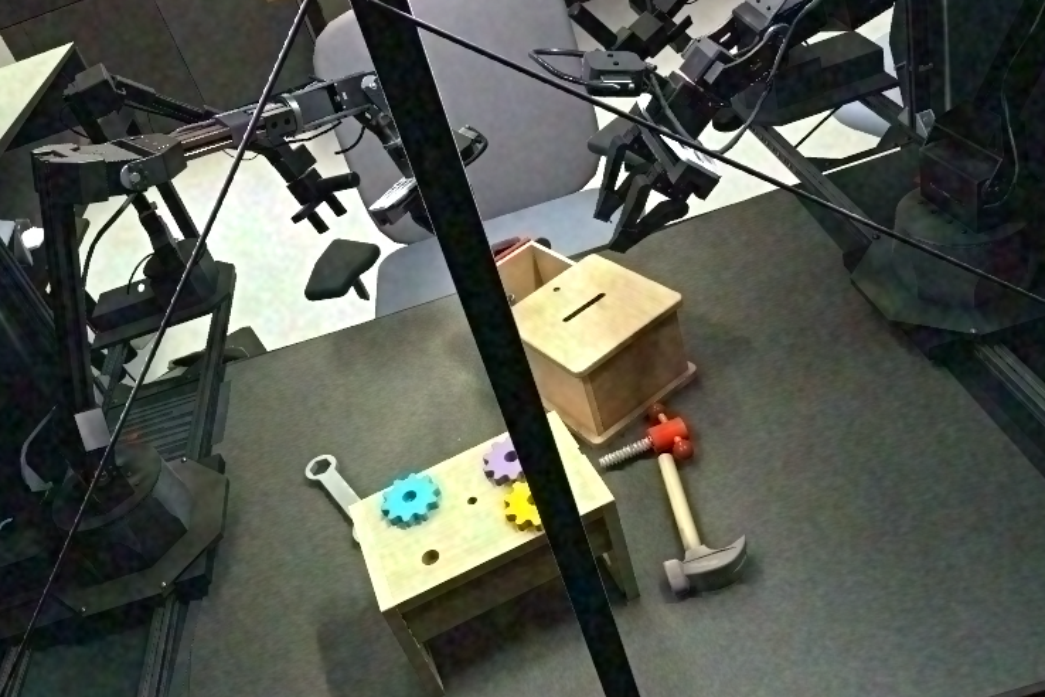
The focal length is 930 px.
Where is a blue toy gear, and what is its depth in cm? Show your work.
Position in the image: (408, 486)
Endpoints: (382, 513), (440, 487)
Size in pixels = √((440 - 382)² + (513 - 487)²) = 64 px
True size ≈ 5.5 cm
Depth = focal length × true size / size in pixels = 930 × 5.5 / 64 = 79.9 cm
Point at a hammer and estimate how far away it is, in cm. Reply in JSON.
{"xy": [714, 571], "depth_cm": 78.7}
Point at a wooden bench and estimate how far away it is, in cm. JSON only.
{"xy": [429, 595], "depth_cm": 73.8}
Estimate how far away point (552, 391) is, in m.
1.017
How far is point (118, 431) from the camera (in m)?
0.425
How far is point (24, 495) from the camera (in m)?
1.193
